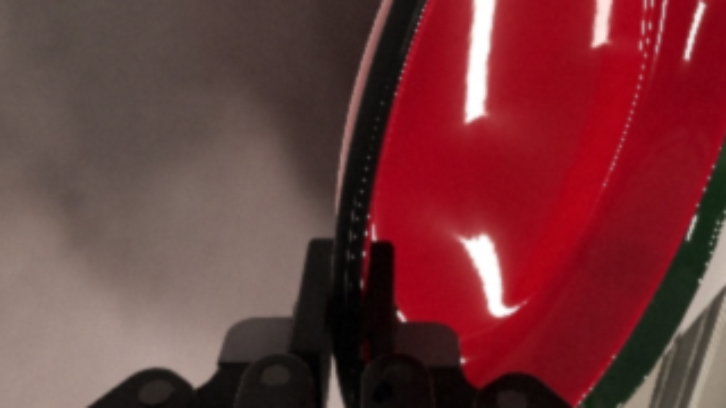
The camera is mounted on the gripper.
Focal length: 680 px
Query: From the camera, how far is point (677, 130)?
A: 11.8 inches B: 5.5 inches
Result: A
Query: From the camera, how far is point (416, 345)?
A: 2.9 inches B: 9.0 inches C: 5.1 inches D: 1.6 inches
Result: C
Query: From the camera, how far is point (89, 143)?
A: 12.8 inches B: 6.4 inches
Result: B
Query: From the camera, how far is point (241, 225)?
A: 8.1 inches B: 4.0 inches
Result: A
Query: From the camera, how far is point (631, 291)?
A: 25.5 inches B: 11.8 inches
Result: B
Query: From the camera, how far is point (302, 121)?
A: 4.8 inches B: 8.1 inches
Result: B
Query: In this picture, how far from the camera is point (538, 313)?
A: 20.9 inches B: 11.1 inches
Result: B
